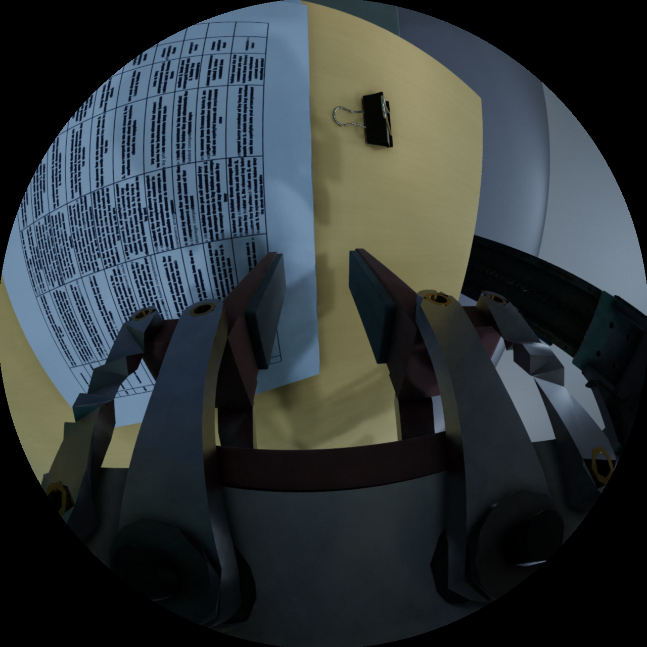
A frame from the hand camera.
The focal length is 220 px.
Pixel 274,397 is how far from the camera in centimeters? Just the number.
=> 20.0
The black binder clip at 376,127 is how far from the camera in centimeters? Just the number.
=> 10.9
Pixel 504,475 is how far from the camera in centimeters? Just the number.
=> 1.3
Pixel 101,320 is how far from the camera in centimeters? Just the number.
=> 8.4
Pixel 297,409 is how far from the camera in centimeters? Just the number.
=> 22.3
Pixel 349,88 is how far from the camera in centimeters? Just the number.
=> 9.5
